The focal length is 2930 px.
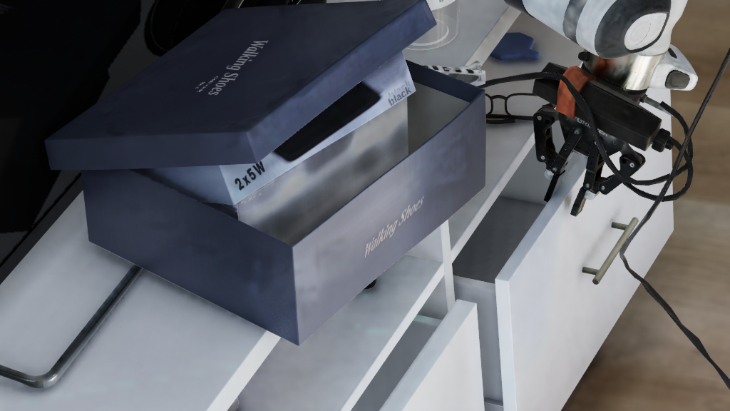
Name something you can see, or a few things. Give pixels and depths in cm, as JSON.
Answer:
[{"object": "dark blue box", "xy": [159, 229], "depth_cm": 284.6}]

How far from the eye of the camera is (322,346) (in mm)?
3116

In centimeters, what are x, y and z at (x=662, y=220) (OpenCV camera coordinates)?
(37.5, 1.9, 369.8)

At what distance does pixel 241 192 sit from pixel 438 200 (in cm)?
23.5

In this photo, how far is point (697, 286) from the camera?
3818 millimetres

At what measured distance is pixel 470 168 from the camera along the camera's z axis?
9.656ft

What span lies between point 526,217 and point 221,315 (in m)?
0.991

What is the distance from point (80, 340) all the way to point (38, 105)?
24.0 centimetres

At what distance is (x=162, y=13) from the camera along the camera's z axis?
3078 mm

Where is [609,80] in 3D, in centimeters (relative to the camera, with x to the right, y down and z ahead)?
(27.0, -13.8, 322.7)

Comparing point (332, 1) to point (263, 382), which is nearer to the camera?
point (263, 382)

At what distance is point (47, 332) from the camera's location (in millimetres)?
2845

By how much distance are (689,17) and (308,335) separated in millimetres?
1684

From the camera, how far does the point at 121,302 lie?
287.4cm

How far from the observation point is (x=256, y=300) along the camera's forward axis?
280.3cm

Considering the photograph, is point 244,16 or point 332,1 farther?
point 332,1

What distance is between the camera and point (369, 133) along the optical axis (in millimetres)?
2895

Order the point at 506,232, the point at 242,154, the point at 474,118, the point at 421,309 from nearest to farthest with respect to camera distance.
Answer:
the point at 242,154 < the point at 474,118 < the point at 421,309 < the point at 506,232
